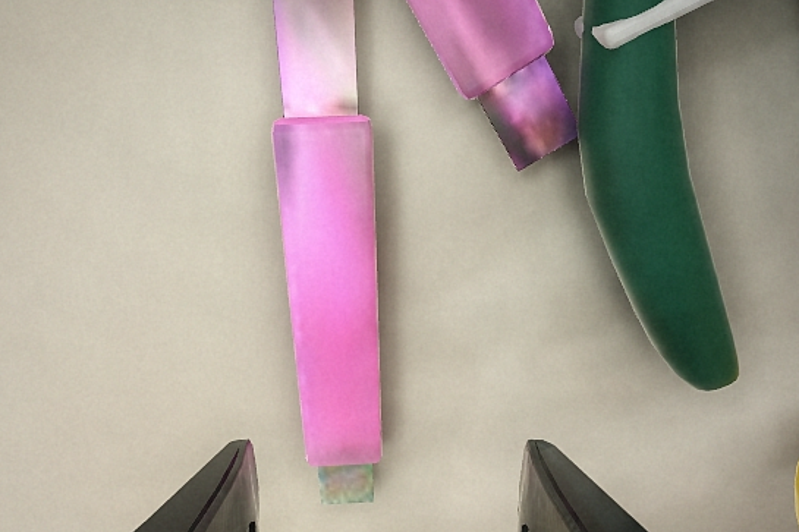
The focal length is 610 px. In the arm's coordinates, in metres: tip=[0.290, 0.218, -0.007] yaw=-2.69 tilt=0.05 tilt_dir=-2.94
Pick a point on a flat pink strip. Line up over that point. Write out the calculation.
Flat pink strip: pixel (318, 104)
Where the gripper would land: (378, 397)
Offset right in the picture ≈ -0.009 m
Offset up in the picture ≈ 0.053 m
Picture right, in the arm's axes = (cos(yaw), sin(yaw)) = (cos(-2.69), sin(-2.69)) = (-0.900, -0.436)
Picture up, in the arm's axes = (-sin(yaw), cos(yaw)) = (0.436, -0.900)
Move = offset right * picture right + offset up * picture up = -0.009 * (-0.900, -0.436) + 0.053 * (0.436, -0.900) = (0.031, -0.044) m
Target = tip + move = (0.290, 0.218) + (0.031, -0.044) = (0.321, 0.174) m
Length of the move = sqrt(0.031^2 + (-0.044)^2) = 0.054 m
Already lined up (within 0.02 m)? 0.054 >= 0.02, so no
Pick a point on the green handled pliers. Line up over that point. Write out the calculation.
Green handled pliers: pixel (685, 311)
Where the gripper would land: (378, 397)
Offset right in the picture ≈ 0.046 m
Offset up in the picture ≈ 0.024 m
Picture right, in the arm's axes = (cos(yaw), sin(yaw)) = (cos(-2.69), sin(-2.69)) = (-0.900, -0.436)
Picture up, in the arm's axes = (-sin(yaw), cos(yaw)) = (0.436, -0.900)
Move = offset right * picture right + offset up * picture up = 0.046 * (-0.900, -0.436) + 0.024 * (0.436, -0.900) = (-0.031, -0.042) m
Target = tip + move = (0.290, 0.218) + (-0.031, -0.042) = (0.259, 0.176) m
Length of the move = sqrt((-0.031)^2 + (-0.042)^2) = 0.052 m
Already lined up (within 0.02 m)? 0.052 >= 0.02, so no
